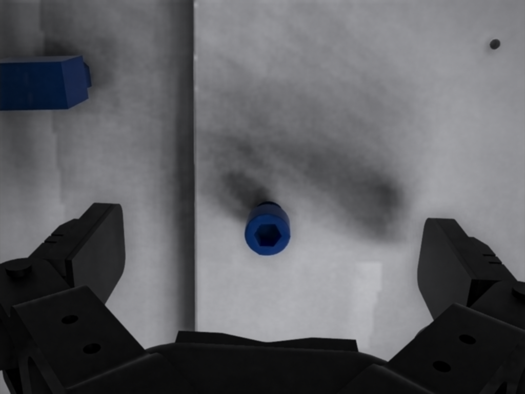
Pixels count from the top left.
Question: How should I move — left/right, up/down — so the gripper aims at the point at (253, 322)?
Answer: Left: 0.006m, down: 0.035m

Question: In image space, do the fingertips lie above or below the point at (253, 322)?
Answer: Above

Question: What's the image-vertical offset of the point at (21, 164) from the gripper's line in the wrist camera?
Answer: Up: 0.015m

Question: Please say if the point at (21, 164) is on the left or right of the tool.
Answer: Left

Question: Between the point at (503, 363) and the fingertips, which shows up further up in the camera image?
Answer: The fingertips

